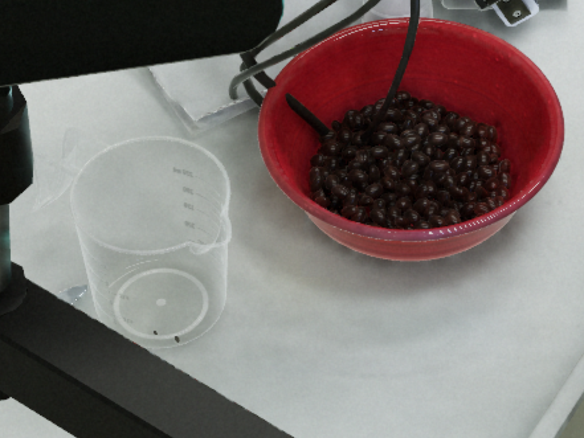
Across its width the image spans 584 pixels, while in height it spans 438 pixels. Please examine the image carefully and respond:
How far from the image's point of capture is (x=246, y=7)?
2.597 ft

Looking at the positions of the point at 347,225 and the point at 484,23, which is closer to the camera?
the point at 347,225

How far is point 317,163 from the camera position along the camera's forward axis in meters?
1.72

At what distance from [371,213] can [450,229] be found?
0.07 m

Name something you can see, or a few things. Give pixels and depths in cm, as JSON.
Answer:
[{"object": "clear measuring jug", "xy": [139, 232], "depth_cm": 168.6}]

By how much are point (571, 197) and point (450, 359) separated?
0.13m

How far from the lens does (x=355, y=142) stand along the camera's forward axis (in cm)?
172.7

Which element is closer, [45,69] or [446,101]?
[45,69]

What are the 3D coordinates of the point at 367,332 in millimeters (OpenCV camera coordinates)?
(39, 60, 1659)

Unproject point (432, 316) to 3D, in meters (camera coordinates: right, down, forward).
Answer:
(0.074, 0.051, 1.665)

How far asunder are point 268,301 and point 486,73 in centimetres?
18.1

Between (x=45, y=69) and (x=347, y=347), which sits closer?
(x=45, y=69)

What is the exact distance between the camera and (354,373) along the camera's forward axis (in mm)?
1640

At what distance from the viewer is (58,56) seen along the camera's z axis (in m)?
0.79

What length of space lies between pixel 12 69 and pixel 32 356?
0.09 meters

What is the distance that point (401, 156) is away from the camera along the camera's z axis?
67.74 inches

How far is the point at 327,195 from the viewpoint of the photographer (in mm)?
1723

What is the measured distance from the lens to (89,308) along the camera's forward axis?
167.8cm
